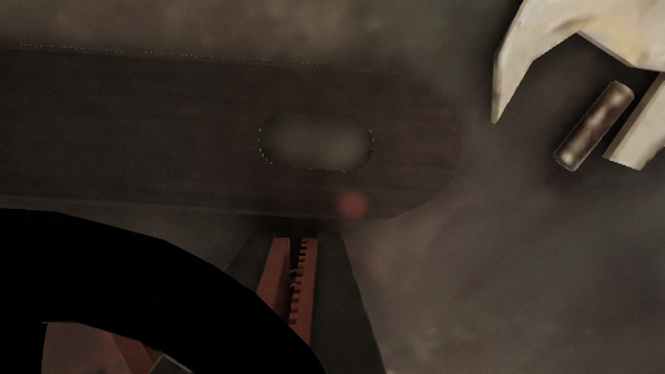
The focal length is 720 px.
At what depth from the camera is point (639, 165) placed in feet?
0.448

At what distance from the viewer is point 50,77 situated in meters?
0.137

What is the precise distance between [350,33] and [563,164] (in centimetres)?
4.8

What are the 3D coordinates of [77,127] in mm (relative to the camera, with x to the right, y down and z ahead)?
(-49, -11, 138)

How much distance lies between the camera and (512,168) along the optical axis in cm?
14.2

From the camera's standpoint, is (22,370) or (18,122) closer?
(22,370)

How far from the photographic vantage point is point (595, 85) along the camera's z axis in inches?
5.50

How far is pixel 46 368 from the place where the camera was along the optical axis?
0.426 feet

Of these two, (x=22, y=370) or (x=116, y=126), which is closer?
(x=22, y=370)

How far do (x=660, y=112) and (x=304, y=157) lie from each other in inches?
2.67

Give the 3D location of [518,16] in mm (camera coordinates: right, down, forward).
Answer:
(34, -32, 133)

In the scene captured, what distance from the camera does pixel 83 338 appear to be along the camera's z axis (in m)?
0.129

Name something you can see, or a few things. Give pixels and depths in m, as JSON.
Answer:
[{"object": "small brown metal cylinder", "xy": [587, 129], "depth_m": 0.136}, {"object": "flat dark metal strip", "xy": [96, 116], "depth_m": 0.138}]

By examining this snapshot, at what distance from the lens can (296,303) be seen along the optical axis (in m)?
0.103

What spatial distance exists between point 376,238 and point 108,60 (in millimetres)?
62

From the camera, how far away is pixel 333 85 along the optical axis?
0.137 meters

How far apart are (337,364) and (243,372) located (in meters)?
0.065
